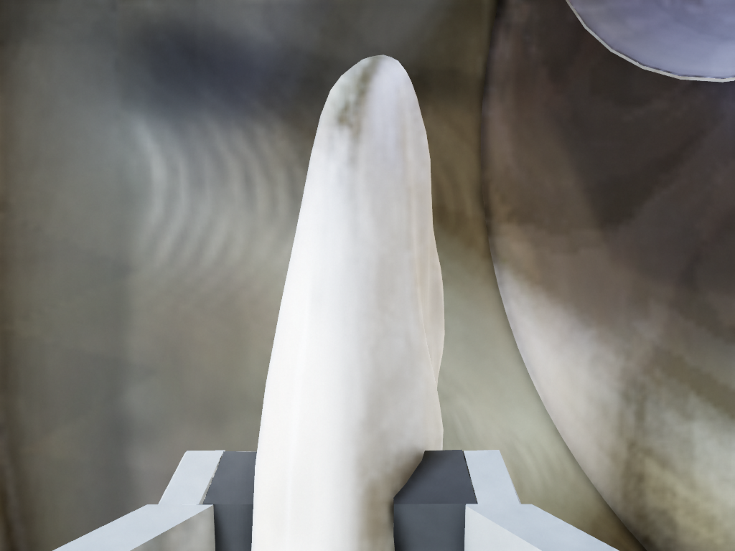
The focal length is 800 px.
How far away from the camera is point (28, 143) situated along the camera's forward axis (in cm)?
21.2

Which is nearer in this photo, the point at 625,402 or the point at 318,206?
the point at 318,206

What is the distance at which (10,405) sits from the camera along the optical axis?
194 millimetres

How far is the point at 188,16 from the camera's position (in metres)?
0.250

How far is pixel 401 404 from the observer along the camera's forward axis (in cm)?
9.5

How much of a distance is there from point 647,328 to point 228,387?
18.5cm

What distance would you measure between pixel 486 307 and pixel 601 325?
0.169ft

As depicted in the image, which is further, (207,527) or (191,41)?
(191,41)

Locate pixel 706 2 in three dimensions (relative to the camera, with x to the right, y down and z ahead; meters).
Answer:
(0.129, -0.104, 0.304)

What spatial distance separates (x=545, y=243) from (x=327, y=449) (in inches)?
11.69

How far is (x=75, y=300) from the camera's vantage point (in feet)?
0.705

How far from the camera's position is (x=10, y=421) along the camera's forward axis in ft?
0.631

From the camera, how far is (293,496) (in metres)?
0.080

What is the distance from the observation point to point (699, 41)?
0.292 m

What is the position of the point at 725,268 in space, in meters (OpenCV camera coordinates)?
(0.142, -0.003, 0.318)

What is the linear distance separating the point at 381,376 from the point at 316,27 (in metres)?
0.228

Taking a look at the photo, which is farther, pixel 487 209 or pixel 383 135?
pixel 487 209
